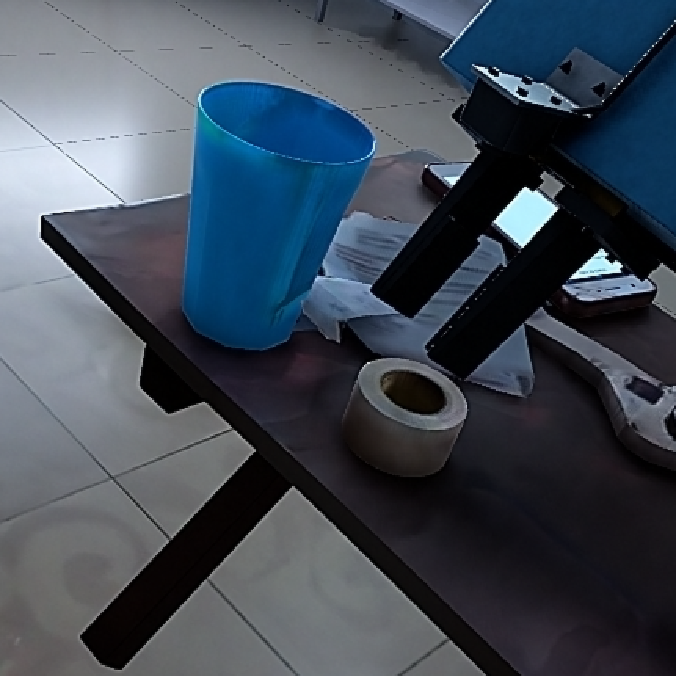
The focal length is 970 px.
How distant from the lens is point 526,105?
30.6 cm

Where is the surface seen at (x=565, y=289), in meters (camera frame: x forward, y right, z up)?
(0.533, 0.126, 0.027)

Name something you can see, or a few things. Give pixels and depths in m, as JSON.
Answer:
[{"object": "blue plastic cup", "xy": [275, 248], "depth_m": 0.390}, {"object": "silver adjustable wrench", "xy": [634, 421], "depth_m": 0.444}, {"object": "tape roll", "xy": [414, 427], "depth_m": 0.370}]

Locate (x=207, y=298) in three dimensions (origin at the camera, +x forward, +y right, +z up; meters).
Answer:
(0.412, -0.054, 0.017)

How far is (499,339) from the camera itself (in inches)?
13.99

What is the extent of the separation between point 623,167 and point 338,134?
147 mm

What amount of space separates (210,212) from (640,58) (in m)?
0.17

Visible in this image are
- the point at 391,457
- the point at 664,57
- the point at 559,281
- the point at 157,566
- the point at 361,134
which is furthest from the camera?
the point at 157,566

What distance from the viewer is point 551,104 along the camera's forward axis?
0.32m

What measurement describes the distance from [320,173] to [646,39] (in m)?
0.12

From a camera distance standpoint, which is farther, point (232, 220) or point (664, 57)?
point (232, 220)

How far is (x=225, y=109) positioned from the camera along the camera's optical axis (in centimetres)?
41.2

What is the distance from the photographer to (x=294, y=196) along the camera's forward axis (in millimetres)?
373

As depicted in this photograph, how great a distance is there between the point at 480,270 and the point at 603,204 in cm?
20.2

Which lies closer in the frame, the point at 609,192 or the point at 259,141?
the point at 609,192

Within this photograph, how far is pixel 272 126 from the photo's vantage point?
0.43m

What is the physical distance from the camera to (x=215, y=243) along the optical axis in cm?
39.5

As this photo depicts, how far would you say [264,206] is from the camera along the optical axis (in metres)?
0.38
